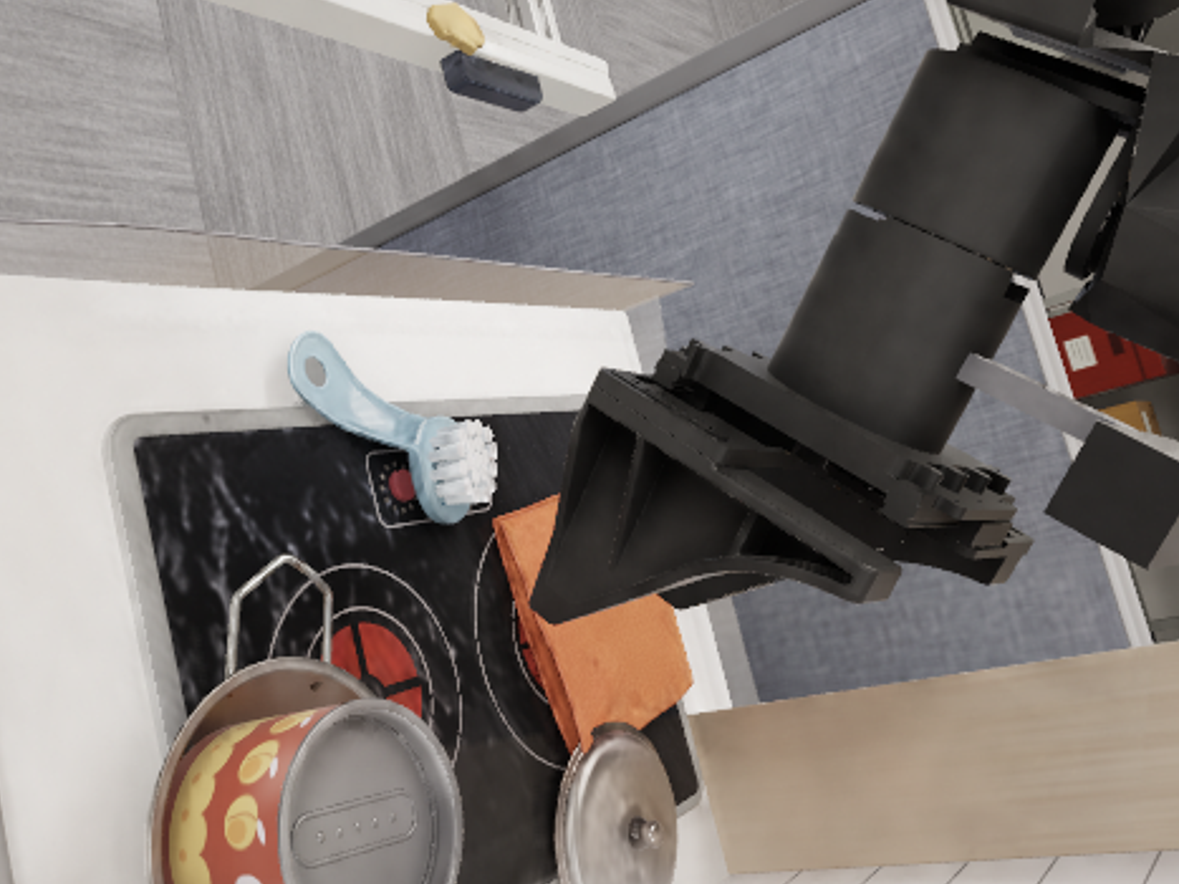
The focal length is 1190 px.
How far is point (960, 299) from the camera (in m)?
0.33
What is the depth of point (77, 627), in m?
0.34
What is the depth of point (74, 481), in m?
0.35
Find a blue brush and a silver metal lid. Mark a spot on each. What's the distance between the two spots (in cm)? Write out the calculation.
Blue brush: at (458, 471), depth ≈ 43.8 cm
Silver metal lid: at (602, 844), depth ≈ 46.4 cm
Gap in the image plane ≈ 15.8 cm
Depth gap = 46.4 − 43.8 = 2.6 cm
Total distance = √(gap in the image plane² + depth gap²) = √(15.8² + 2.6²) = 16.0 cm
